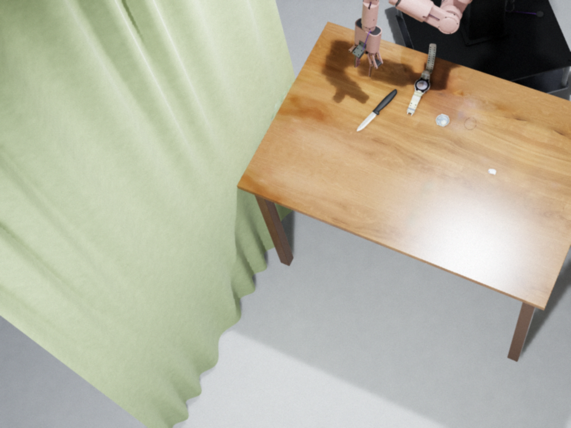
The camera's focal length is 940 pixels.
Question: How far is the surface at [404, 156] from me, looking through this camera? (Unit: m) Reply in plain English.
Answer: About 3.06 meters from the camera.

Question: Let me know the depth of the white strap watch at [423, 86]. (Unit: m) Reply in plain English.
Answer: Maybe 3.14 meters.

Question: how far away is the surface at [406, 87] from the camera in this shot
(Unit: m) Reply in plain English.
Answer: About 3.16 meters from the camera.

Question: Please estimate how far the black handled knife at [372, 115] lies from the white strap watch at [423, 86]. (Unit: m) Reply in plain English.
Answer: About 0.20 meters apart.

